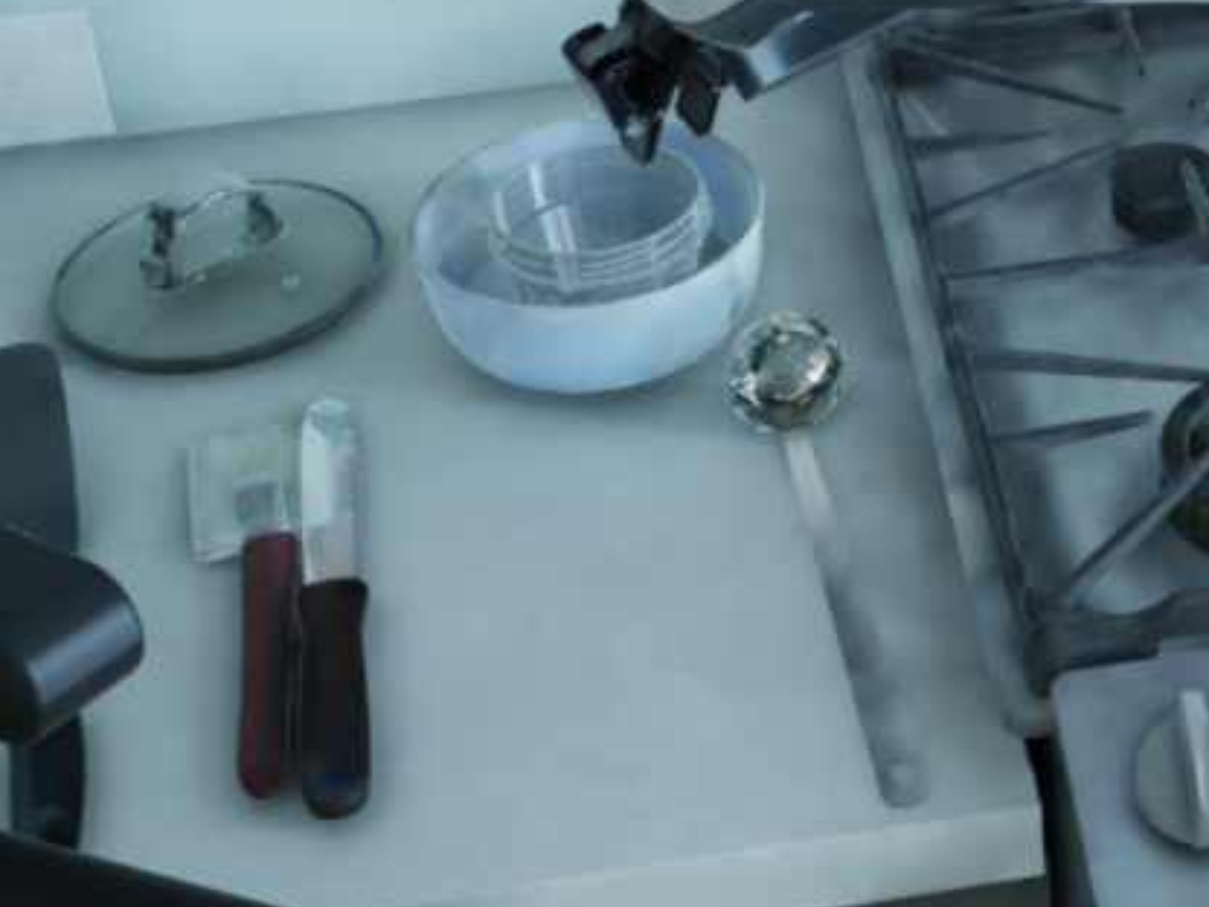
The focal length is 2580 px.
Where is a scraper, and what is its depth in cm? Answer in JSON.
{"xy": [242, 472], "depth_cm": 122.2}
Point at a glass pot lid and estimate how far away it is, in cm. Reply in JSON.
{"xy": [222, 277], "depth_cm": 133.5}
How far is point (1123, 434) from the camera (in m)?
1.28
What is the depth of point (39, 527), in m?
1.18
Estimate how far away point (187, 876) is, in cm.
101.4
